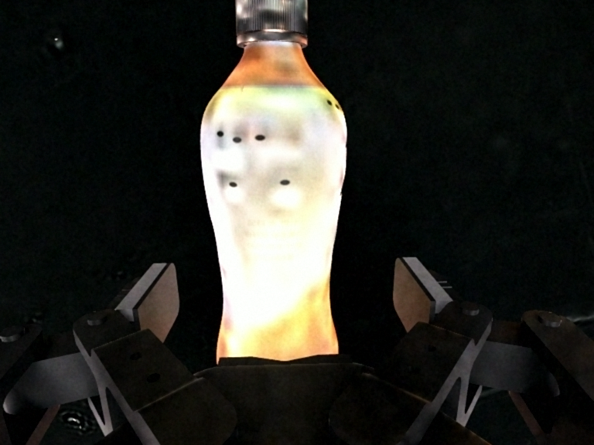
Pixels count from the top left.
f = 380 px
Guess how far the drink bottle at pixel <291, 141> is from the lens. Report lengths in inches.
5.8 inches.
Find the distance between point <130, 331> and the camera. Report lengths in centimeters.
9.7 centimeters.
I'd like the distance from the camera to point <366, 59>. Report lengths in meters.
0.201 meters.
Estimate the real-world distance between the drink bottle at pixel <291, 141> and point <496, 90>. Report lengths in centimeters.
13.2 centimeters.
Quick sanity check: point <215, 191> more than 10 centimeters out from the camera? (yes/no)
Yes.
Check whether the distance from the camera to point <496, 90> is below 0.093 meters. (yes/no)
No.
